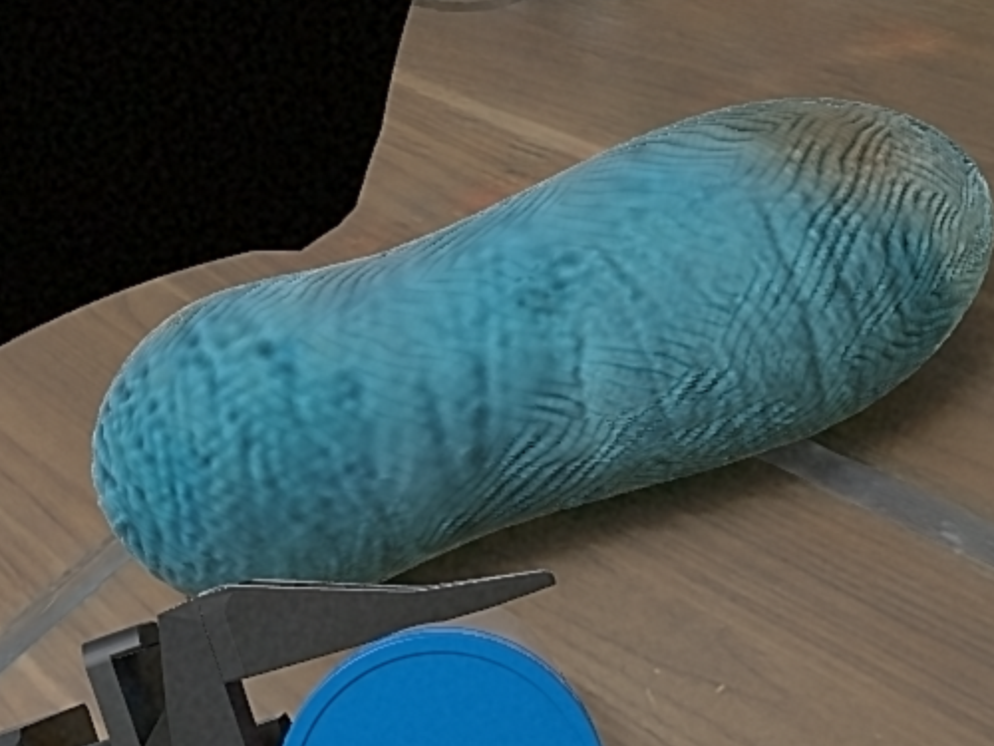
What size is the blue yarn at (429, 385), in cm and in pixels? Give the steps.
Real size: about 31.3 cm
Edges: (99, 498), (989, 195)
Size in pixels = sqrt((989 - 99)^2 + (498 - 195)^2) = 940 px
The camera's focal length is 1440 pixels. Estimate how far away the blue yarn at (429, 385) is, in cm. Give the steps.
Depth = focal length * real size / size in pixels = 1440 * 31.3 / 940 = 47.9 cm
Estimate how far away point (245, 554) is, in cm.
48.0
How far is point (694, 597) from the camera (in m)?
0.499
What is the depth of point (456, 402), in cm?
46.8
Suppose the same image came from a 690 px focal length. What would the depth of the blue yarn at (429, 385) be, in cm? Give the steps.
Depth = focal length * real size / size in pixels = 690 * 31.3 / 940 = 23.0 cm
